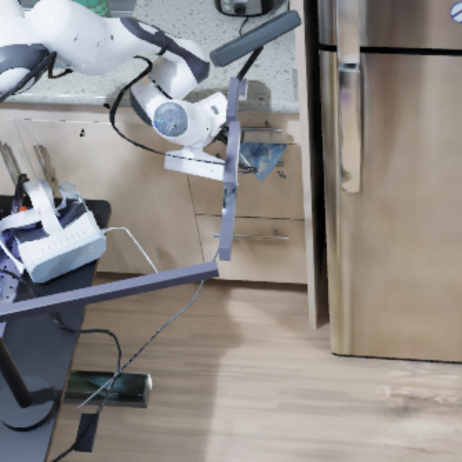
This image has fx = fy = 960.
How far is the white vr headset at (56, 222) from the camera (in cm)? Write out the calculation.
Physical size ≈ 19.0 cm
Endpoints: (8, 253), (85, 205)
Size in pixels = √((85 − 8)² + (253 − 205)²) = 91 px
Depth = focal length × physical size / size in pixels = 960 × 19.0 / 91 = 200.4 cm
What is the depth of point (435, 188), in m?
2.125
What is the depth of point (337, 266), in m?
2.392
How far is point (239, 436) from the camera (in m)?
2.601
